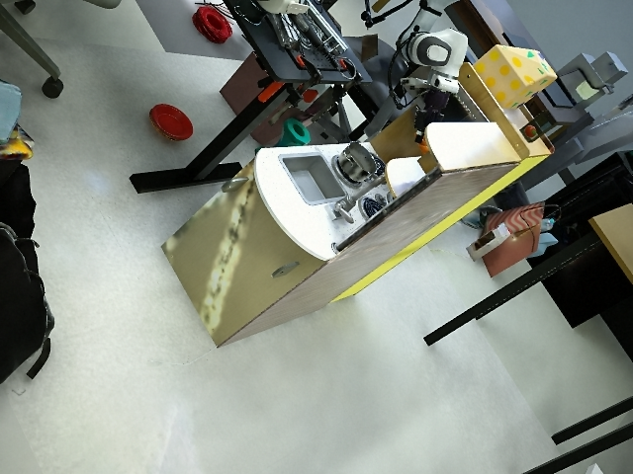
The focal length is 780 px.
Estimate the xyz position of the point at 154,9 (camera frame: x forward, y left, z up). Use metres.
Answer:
(3.435, 0.714, 1.007)

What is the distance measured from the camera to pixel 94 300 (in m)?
2.282

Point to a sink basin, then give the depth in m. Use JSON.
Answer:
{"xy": [316, 177], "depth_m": 2.524}

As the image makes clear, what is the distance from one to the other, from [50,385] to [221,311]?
62.7 cm

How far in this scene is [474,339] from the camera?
3.793 meters

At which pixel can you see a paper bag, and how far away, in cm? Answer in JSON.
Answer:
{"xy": [522, 236], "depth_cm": 425.1}

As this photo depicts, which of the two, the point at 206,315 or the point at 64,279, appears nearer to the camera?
the point at 64,279

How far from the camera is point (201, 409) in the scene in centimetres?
233.4

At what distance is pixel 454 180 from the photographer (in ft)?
7.079

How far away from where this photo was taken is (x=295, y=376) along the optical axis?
8.908 feet

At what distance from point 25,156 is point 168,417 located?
889 millimetres

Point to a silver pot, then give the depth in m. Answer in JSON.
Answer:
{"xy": [361, 162], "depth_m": 2.600}

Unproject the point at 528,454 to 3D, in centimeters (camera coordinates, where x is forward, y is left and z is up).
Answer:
(353.6, -96.5, -99.2)

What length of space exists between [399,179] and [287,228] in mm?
356

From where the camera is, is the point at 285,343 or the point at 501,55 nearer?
the point at 501,55

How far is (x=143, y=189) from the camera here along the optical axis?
2657 mm

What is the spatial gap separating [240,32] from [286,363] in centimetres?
189.8

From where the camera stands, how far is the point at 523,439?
358.0 centimetres

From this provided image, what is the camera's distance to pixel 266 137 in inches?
133.43

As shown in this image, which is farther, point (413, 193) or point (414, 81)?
point (414, 81)
